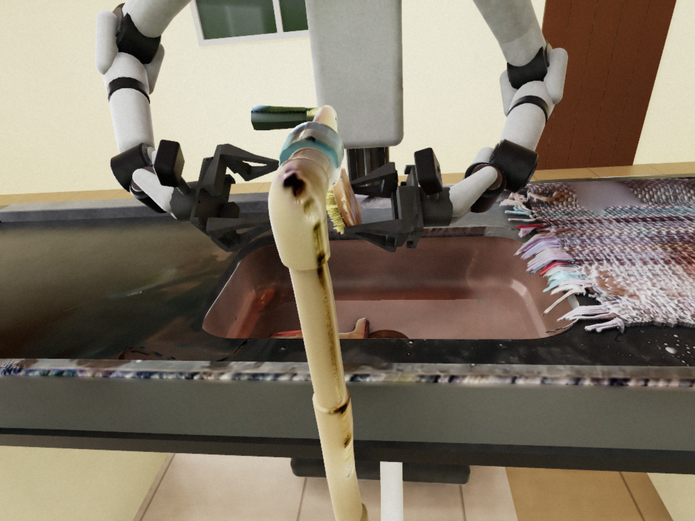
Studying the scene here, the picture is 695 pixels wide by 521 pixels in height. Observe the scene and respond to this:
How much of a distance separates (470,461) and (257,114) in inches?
14.28

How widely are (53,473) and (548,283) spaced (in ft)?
3.415

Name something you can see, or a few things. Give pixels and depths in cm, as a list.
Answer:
- beige pipe tap (311,174): 20.9 cm

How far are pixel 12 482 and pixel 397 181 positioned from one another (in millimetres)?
908

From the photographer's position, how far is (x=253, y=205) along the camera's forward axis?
33.45 inches

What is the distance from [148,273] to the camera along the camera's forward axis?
669 millimetres

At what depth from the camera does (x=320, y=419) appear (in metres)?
0.283

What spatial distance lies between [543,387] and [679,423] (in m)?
0.112

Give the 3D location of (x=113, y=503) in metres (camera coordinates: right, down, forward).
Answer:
(-0.597, 0.621, 1.050)

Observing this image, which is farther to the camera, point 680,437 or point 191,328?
point 191,328

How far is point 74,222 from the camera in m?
0.894

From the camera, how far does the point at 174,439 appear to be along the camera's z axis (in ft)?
1.267

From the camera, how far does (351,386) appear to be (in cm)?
33.5

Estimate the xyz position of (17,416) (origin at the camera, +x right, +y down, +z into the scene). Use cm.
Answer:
(-32.2, 15.2, 40.1)

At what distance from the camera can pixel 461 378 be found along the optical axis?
12.67 inches

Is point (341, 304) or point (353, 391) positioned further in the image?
point (341, 304)

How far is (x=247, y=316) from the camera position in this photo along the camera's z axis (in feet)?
2.406

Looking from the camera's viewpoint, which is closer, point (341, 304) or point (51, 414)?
point (51, 414)
